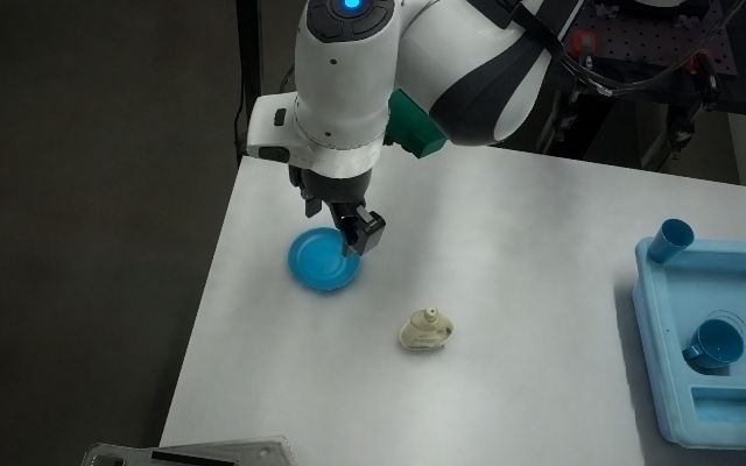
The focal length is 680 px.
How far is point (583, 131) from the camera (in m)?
1.29
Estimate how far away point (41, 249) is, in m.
1.64
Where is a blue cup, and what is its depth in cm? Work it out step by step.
Location: (727, 344)
Opposite edges: (712, 319), (712, 367)
Apparent size = 367 - 319 = 48 px
Actual size: about 6.1 cm
Distance from the camera = focal length * actual size / apparent size = 680 * 6.1 / 48 = 86.4 cm
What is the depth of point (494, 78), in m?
0.55
